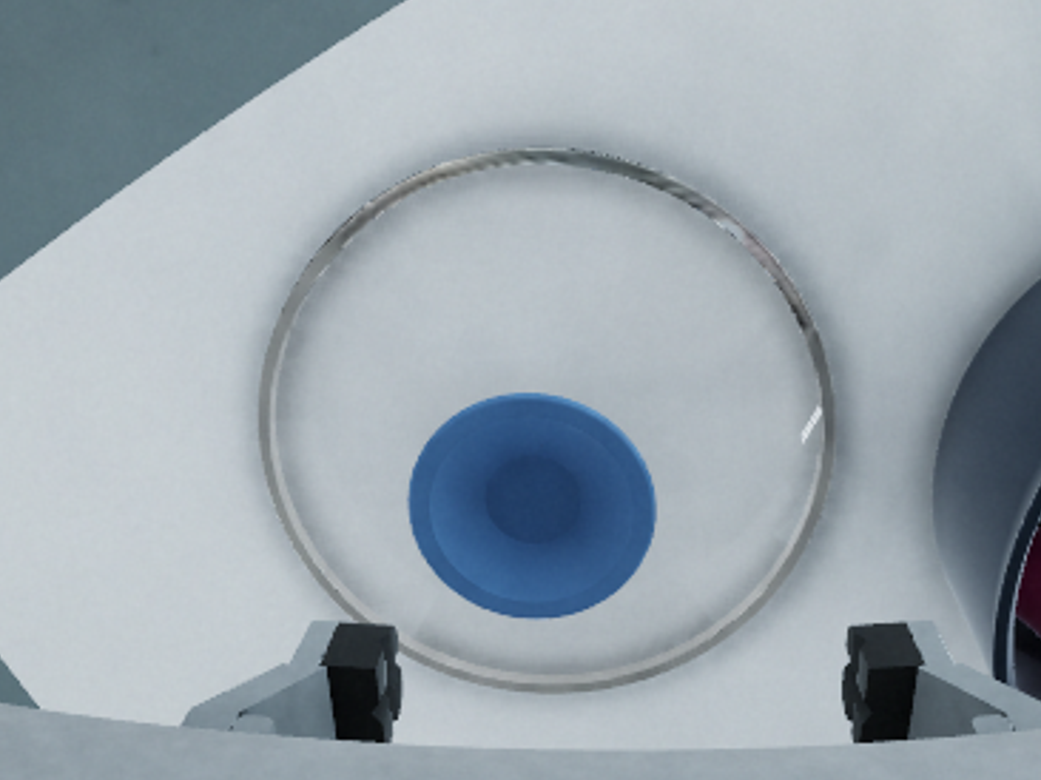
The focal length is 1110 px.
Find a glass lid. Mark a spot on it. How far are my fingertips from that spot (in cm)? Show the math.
Where the fingertips would meet: at (622, 658), depth ≈ 18.6 cm
Glass lid: at (630, 454), depth ≈ 26.2 cm
Forward = object depth - fingertip depth = 26.2 - 18.6 = 7.6 cm
Right of the fingertips ≈ 0.2 cm
Down from the fingertips ≈ -2.6 cm
Distance = √(forward² + right² + down²) = √(7.6² + 0.2² + (-2.6)²) = 8.0 cm
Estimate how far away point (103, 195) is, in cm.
105.2
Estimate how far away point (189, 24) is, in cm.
101.3
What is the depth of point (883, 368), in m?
0.315
